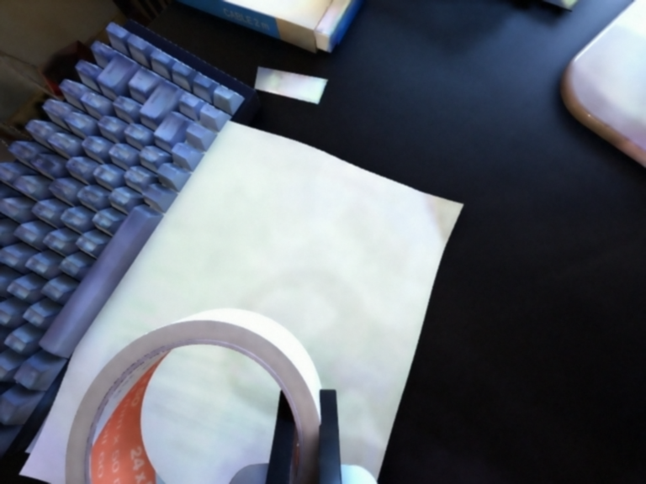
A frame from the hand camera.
alignment move for the keyboard at [145, 87]?
Options: 5.0 inches to the right / 6.2 inches up | 5.0 inches to the left / 6.2 inches up | 5.0 inches to the right / 6.2 inches down | 5.0 inches to the left / 6.2 inches down

5.0 inches to the left / 6.2 inches up

Depth of the paper slip at [304, 86] from the viewer?
Options: 8.3 inches | 14.1 inches

8.3 inches

Shift the hand to face the paper slip at [304, 86]: how much over and up or down?
Options: 0.4 inches to the left / 6.6 inches up | 0.4 inches to the left / 6.6 inches down

0.4 inches to the left / 6.6 inches up

Advance the TCP 2 inches along its approach direction: would it remain short of the keyboard at [145, 87]?
Options: No | Yes

Yes

